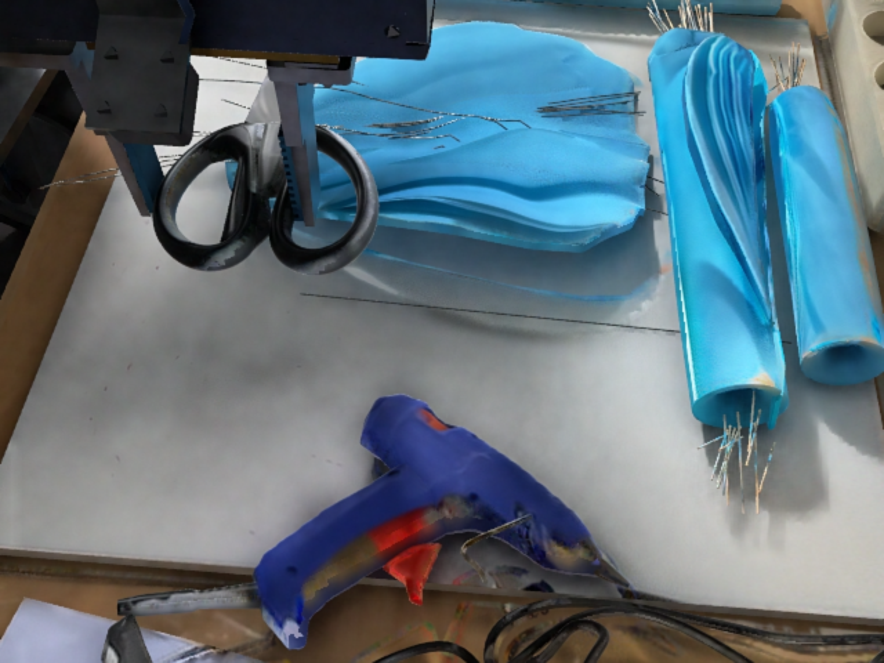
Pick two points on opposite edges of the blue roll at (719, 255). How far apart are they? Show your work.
Physical size ≈ 4.5 cm
Edges: (672, 261), (769, 249)
Size in the image = √((769 − 672)² + (261 − 249)²) = 98 px
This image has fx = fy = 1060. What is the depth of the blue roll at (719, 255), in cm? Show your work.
Depth = focal length × physical size / size in the image = 1060 × 4.5 / 98 = 48.7 cm
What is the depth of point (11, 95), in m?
0.604
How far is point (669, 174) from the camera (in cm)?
54.0
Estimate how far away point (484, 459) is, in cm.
44.1
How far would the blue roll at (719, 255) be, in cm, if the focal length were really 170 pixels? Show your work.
Depth = focal length × physical size / size in the image = 170 × 4.5 / 98 = 7.8 cm
